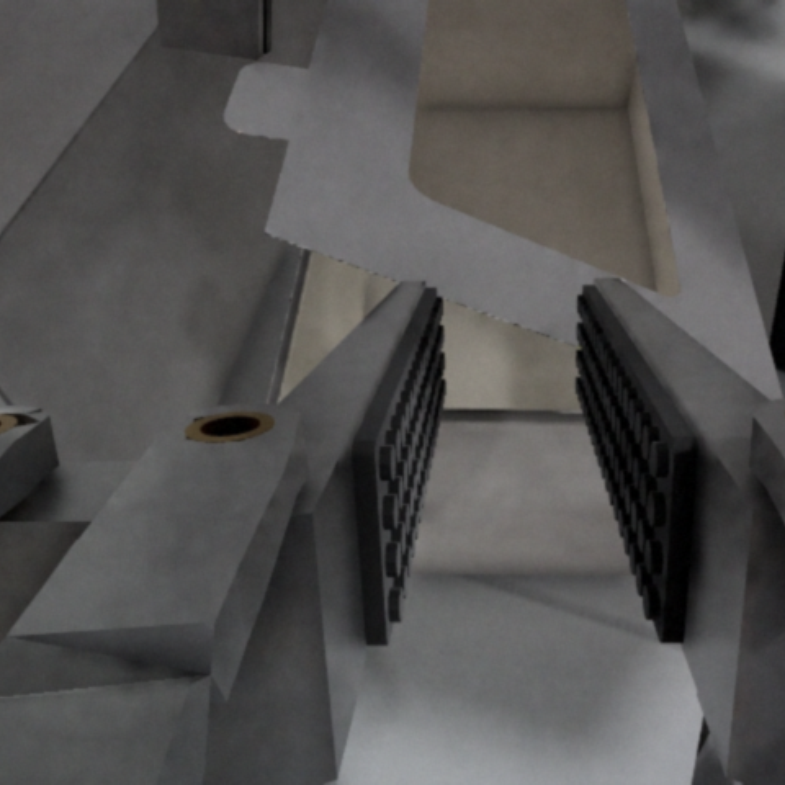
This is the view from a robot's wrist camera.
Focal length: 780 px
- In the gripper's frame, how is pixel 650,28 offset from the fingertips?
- Right: 5.0 cm, up: 6.9 cm and forward: 16.4 cm.
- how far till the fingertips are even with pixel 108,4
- 11.3 cm.
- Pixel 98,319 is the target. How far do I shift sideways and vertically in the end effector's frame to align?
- Left: 10.7 cm and down: 1.2 cm.
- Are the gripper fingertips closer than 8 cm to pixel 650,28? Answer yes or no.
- No.
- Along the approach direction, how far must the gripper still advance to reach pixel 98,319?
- 6.9 cm.
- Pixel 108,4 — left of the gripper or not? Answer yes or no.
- Yes.
